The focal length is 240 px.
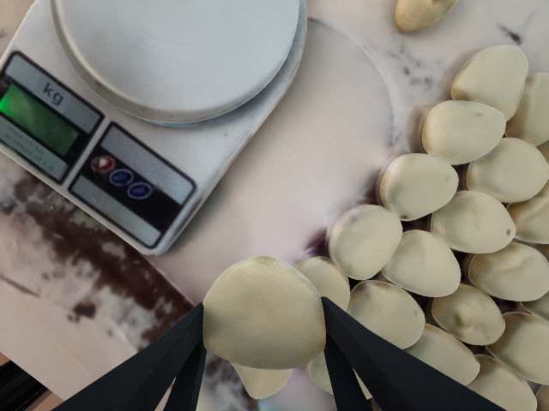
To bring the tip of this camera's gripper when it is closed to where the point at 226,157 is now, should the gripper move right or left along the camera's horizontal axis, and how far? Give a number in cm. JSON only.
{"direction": "left", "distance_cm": 2.7}

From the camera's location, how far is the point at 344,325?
0.08m

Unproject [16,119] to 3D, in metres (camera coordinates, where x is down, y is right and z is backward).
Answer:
(-0.056, -0.169, -0.155)

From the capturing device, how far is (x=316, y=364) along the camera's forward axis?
0.16 metres

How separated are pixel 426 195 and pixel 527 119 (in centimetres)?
9.7

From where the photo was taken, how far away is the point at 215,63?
141 mm

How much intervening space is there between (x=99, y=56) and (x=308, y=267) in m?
0.18

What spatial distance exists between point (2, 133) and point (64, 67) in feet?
0.20

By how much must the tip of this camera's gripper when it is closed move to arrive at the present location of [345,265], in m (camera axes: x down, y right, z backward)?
(-0.007, 0.053, -0.054)

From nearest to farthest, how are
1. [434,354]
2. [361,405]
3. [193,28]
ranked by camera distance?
[361,405]
[193,28]
[434,354]

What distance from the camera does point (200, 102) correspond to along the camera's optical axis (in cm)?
14.0

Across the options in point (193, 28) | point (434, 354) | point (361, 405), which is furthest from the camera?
point (434, 354)

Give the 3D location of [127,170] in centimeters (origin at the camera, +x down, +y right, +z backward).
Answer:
(-2.3, -9.7, -15.6)

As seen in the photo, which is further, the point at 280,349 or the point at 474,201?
the point at 474,201

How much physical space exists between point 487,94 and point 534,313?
169mm

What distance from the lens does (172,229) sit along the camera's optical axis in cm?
16.1

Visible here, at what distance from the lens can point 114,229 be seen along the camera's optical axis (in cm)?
16.2

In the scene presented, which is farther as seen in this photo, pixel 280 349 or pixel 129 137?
pixel 129 137

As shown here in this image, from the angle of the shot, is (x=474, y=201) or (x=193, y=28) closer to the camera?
(x=193, y=28)

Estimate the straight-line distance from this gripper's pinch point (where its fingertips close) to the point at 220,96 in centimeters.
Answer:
12.1

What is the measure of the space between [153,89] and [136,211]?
7.8 cm

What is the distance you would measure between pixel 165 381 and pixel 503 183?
22.6cm

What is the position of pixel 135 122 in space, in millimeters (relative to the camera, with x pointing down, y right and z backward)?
(-54, -90, -154)

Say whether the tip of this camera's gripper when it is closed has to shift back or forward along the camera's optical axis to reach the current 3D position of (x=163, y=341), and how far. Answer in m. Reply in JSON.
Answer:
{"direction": "back", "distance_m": 0.038}

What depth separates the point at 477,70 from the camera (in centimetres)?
17.0

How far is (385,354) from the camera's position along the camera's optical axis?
61 millimetres

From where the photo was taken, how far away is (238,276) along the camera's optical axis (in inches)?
3.75
